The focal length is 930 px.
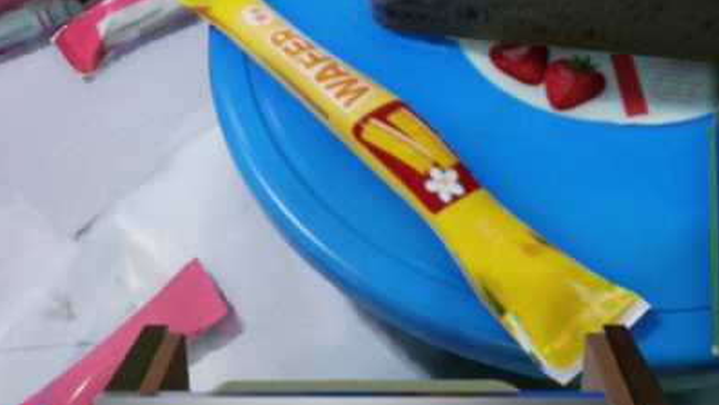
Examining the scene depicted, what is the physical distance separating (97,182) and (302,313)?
0.117m

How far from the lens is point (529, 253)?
0.997ft

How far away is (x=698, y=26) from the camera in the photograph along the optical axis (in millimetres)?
340

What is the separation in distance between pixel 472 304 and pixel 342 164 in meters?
0.074

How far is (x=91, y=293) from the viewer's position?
1.289ft

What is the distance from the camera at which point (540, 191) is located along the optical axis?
0.333 m

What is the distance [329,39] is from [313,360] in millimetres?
130

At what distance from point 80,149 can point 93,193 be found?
1.04 inches

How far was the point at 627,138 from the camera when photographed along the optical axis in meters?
0.344

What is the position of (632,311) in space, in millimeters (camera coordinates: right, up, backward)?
(88, -35, -298)

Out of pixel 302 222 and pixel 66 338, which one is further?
pixel 66 338

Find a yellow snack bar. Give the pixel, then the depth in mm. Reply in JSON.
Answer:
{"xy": [532, 298], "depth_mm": 297}

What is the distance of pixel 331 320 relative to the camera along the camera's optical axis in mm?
378

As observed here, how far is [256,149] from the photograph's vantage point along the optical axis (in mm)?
352

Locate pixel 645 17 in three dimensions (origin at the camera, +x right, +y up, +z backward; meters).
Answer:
(0.106, 0.069, -0.341)

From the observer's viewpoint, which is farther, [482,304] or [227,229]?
[227,229]

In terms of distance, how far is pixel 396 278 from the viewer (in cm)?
31.8
